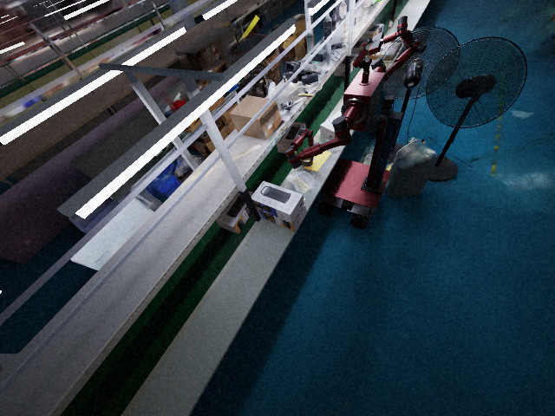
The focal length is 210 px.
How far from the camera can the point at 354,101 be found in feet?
4.59

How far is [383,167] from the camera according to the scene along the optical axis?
1876 millimetres

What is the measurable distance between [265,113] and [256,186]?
69.7 centimetres

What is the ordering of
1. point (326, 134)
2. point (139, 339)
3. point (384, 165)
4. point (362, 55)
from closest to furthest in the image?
point (362, 55), point (139, 339), point (384, 165), point (326, 134)

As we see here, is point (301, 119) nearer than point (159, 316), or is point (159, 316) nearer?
point (159, 316)

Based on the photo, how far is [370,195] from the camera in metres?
2.11

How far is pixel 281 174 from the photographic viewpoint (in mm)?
2027

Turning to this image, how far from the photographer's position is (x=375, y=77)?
1.47 metres

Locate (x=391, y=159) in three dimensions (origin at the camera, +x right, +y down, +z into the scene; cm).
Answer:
(148.2, -63.7, 274.5)

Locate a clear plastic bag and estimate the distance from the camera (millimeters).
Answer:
[303,178], 1907 millimeters

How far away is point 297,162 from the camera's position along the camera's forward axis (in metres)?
1.57

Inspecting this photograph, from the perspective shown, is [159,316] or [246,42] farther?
[246,42]

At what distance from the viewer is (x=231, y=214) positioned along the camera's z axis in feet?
5.62

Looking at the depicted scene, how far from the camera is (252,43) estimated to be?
249.6cm

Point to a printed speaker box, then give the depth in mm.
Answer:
(266,202), 1545 mm

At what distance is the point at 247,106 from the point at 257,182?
68.5cm

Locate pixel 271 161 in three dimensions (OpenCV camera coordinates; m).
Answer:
(-0.058, -0.473, 2.155)

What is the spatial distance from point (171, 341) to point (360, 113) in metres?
1.97

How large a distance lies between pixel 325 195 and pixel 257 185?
0.87 metres
